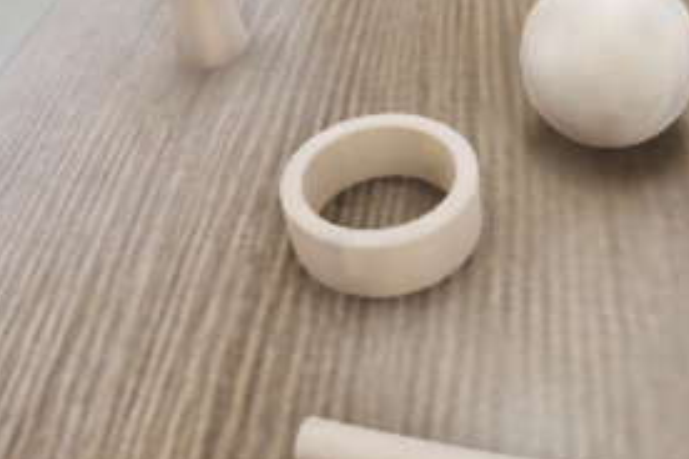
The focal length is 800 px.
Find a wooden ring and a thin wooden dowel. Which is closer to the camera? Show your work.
Wooden ring: at (313, 178), depth ≈ 17.1 cm
Thin wooden dowel: at (390, 457), depth ≈ 11.7 cm
Compare the depths: 11.7 < 17.1
Closer to the camera: thin wooden dowel
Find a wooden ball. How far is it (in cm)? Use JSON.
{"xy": [577, 41], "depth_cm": 16.0}
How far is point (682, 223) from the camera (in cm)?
16.1
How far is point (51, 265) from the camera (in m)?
0.173
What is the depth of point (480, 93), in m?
0.206
